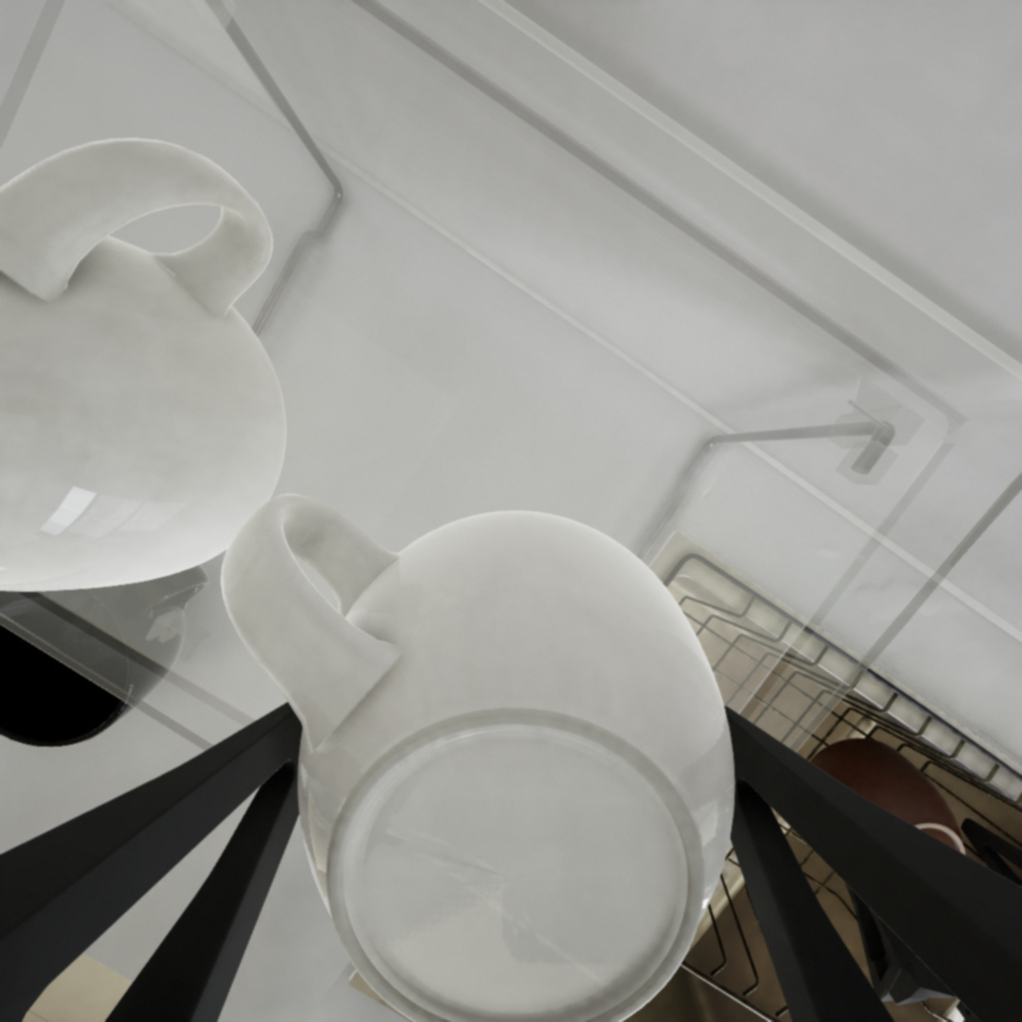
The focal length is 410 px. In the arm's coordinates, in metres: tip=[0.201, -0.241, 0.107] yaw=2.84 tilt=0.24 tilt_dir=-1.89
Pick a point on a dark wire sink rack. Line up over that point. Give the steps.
Dark wire sink rack: pixel (992, 773)
Going straight down, the gripper lands at: (515, 646)
Offset right in the picture ≈ 0.338 m
Offset up in the picture ≈ -0.139 m
Picture right, in the arm's axes = (cos(yaw), sin(yaw)) = (cos(2.84), sin(2.84)) = (-0.955, 0.297)
Picture up, in the arm's axes = (-sin(yaw), cos(yaw)) = (-0.297, -0.955)
Move = offset right × picture right + offset up × picture up = 0.338 × (-0.955, 0.297) + (-0.139) × (-0.297, -0.955) = (-0.282, 0.233) m
Target = tip + move = (0.201, -0.241) + (-0.282, 0.233) = (-0.081, -0.008) m
Length of the move = √((-0.282)² + 0.233²) = 0.366 m
Already lined up (within 0.02 m)? 0.366 ≥ 0.02, so no
